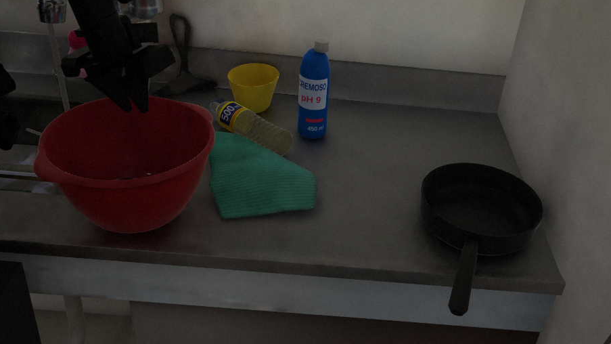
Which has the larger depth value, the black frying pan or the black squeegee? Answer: The black squeegee.
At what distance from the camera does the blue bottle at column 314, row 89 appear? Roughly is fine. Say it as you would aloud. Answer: Four feet.
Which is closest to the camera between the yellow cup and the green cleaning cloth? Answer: The green cleaning cloth.
